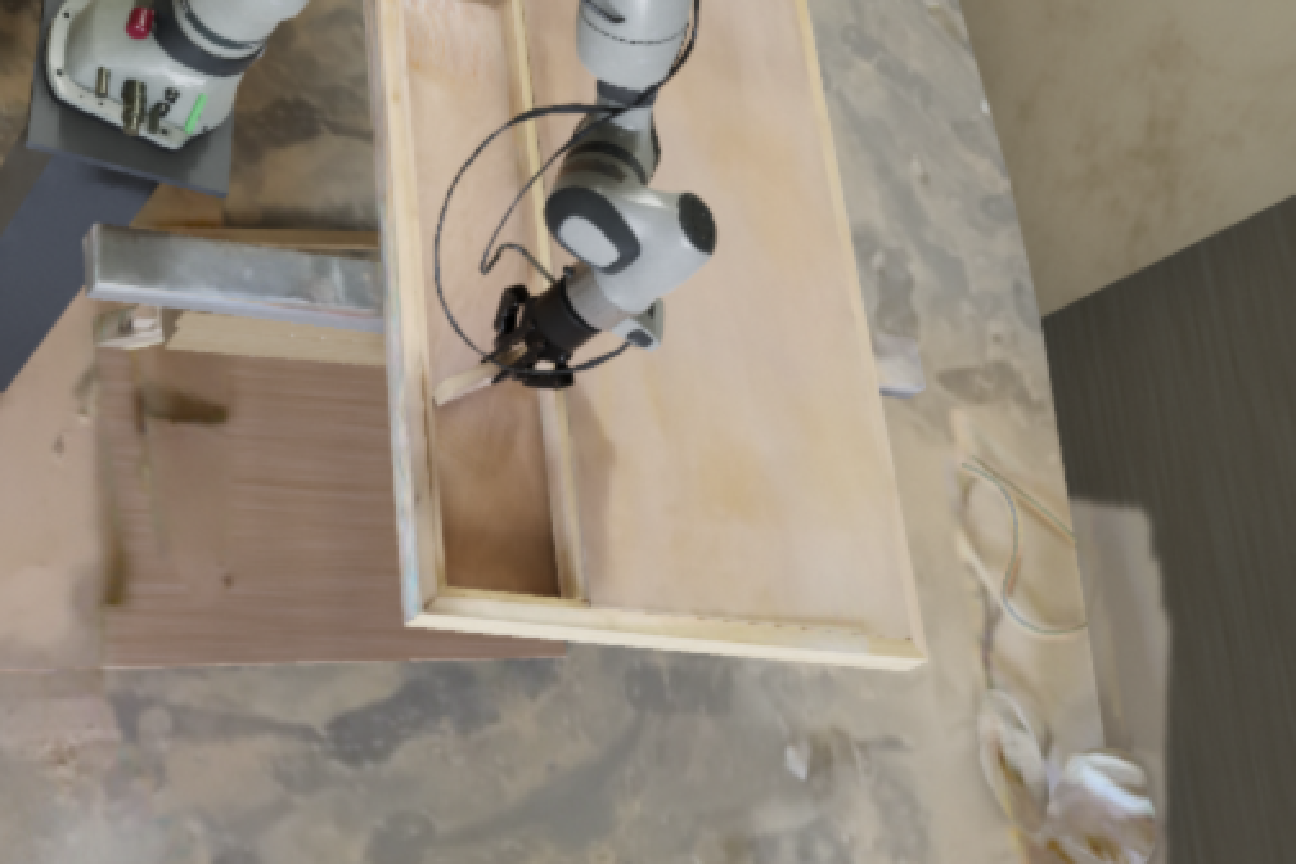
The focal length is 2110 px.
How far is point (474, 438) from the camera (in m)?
2.441
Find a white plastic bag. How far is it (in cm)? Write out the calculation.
Position in the image: (1119, 816)
Edge pixels: (1057, 783), (1156, 824)
Apparent size = sqrt((1156 - 1057)^2 + (824 - 783)^2) = 107 px
True size ≈ 18.5 cm
Distance from the camera = focal length * true size / apparent size = 2110 * 18.5 / 107 = 364.8 cm
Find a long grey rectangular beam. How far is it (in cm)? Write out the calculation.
Position in the image: (263, 309)
Edge pixels: (84, 279), (383, 319)
Apparent size = sqrt((383 - 84)^2 + (319 - 279)^2) = 302 px
True size ≈ 35.7 cm
Distance from the camera = focal length * true size / apparent size = 2110 * 35.7 / 302 = 249.4 cm
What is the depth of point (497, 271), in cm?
257.1
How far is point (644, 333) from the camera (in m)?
2.326
